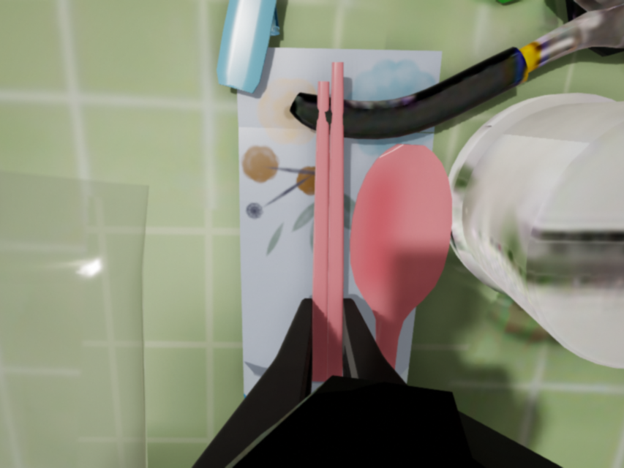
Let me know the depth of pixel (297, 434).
2.0 cm.
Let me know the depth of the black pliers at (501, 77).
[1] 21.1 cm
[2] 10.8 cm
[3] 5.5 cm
2
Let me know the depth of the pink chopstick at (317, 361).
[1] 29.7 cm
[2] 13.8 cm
2
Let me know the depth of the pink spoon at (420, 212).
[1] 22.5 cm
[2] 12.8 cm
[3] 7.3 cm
2
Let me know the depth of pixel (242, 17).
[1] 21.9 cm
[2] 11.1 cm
2
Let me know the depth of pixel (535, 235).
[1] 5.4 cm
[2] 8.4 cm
2
